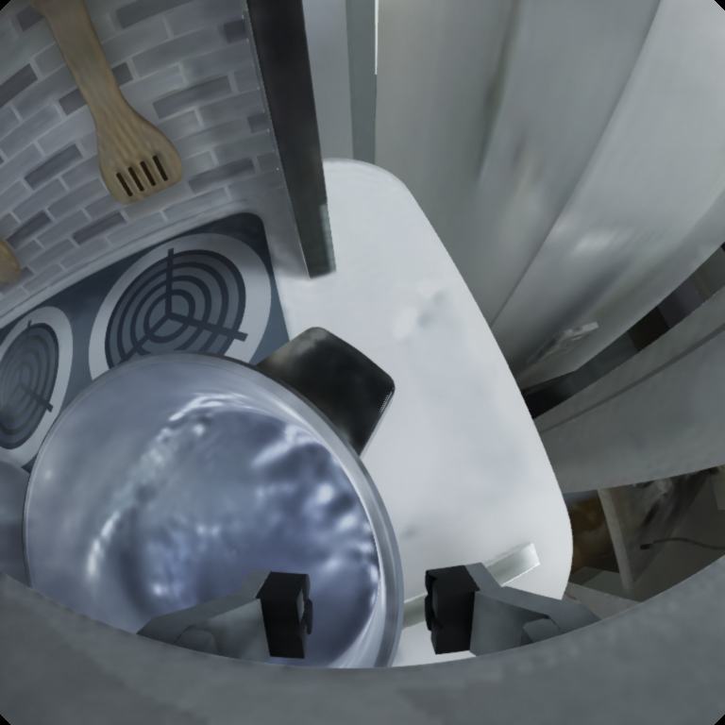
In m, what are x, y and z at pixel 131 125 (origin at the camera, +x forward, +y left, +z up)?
(0.118, 0.116, 0.119)

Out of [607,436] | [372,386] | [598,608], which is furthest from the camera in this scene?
[598,608]

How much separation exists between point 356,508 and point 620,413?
1.246ft

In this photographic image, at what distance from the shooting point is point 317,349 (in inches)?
3.63

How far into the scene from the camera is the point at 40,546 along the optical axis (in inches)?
2.73

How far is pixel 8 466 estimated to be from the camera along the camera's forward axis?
10.7 centimetres

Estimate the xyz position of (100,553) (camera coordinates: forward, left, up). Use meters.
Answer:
(0.099, 0.107, -0.078)

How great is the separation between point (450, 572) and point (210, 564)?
99 mm

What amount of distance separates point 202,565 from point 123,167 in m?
0.201

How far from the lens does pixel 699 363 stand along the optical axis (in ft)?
0.696

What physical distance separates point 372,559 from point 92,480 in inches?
4.43

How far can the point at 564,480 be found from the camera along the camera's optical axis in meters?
0.486

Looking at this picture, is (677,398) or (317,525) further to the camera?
(677,398)

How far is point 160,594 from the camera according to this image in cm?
10.8

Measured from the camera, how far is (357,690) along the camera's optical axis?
0.086 ft

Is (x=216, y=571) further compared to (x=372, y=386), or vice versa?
(x=216, y=571)

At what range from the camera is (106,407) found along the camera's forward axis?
9.3cm
